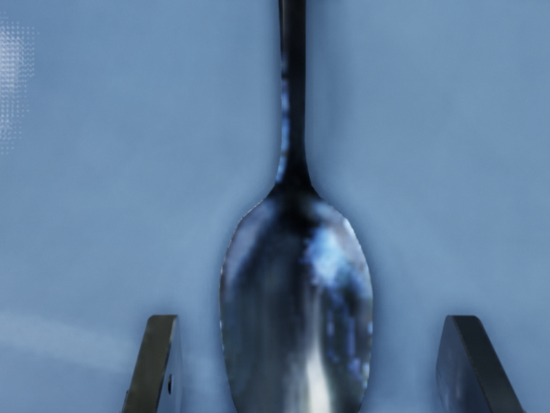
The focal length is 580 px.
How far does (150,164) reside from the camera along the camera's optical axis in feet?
0.482

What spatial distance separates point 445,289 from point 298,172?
4.9 centimetres

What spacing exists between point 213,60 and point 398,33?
47mm

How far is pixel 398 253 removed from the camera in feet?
0.488

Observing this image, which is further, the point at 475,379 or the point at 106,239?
the point at 106,239

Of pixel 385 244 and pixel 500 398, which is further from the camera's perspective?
pixel 385 244

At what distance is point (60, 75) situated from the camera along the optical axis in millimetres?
146

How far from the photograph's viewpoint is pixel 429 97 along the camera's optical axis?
148mm

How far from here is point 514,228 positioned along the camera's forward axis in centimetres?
14.9

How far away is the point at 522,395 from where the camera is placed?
15.1 cm

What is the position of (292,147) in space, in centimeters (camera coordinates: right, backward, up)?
(0.4, -13.6, 1.4)

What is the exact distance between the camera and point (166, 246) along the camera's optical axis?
0.484 feet

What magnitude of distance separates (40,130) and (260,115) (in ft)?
0.182

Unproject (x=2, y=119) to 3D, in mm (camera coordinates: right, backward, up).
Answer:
(-69, -146, 22)

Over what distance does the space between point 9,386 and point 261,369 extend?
64 millimetres

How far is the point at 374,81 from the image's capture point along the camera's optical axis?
0.147 meters

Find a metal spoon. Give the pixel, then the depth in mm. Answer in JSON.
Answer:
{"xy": [287, 346], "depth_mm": 140}
